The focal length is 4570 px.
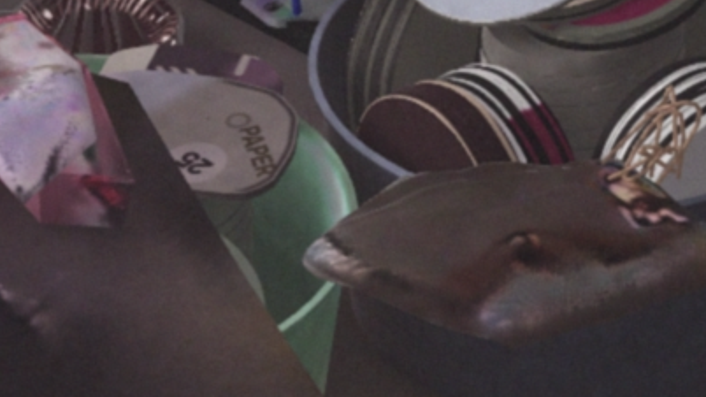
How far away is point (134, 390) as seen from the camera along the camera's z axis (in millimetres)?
2947

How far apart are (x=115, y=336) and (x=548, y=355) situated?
35.88 inches

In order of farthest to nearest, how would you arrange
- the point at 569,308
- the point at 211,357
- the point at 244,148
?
the point at 244,148, the point at 569,308, the point at 211,357

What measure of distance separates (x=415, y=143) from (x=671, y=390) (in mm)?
312

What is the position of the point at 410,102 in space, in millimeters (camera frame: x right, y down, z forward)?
(48, -80, 3811)

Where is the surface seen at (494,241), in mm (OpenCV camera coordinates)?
(109, 33, 3527)

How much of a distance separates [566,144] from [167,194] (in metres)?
0.744

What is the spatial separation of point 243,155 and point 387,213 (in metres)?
0.258

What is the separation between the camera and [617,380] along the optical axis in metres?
3.868

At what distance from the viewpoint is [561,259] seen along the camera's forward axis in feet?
11.543

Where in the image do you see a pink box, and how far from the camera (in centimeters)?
(7, 69), 314.6 centimeters

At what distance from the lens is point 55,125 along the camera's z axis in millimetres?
3079

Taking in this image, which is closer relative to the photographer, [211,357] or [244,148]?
[211,357]

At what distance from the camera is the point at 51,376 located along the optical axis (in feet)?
9.712

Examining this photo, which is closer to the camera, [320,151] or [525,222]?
[525,222]

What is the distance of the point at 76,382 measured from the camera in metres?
2.955

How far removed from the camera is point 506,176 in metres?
3.599

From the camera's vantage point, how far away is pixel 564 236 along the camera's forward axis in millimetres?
3533
